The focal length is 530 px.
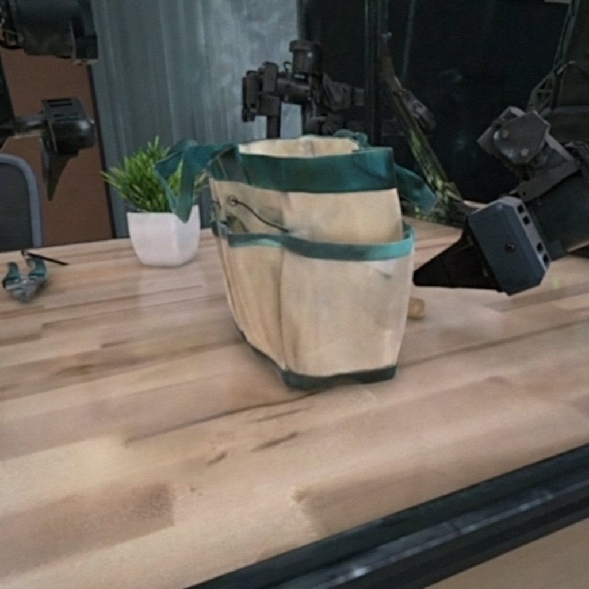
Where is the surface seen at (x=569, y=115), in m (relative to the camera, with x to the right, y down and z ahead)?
(0.303, -0.197, 0.580)

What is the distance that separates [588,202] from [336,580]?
0.995ft

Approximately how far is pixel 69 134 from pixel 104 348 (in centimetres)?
21.8

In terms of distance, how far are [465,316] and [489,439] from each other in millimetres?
185

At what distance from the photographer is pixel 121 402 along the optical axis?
32.9 cm

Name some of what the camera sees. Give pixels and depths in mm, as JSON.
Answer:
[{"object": "pruning shears", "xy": [31, 285], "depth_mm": 556}, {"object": "green potted plant", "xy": [173, 242], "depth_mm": 627}]

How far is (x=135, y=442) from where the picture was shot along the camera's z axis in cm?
28.7

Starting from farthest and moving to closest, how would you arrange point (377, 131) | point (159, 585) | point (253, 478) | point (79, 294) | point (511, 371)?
point (377, 131) → point (79, 294) → point (511, 371) → point (253, 478) → point (159, 585)

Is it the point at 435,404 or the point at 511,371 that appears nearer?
the point at 435,404

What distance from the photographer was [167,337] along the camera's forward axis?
429mm

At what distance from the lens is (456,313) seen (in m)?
0.453

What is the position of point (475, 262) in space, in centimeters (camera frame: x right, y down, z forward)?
(13.1, -2.3, 38.2)

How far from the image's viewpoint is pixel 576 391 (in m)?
0.317

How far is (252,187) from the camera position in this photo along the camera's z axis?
32.4cm

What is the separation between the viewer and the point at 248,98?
1.074 metres

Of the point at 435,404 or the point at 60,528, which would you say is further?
the point at 435,404

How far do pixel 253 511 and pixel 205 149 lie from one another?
0.191 metres

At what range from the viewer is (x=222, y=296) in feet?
1.724
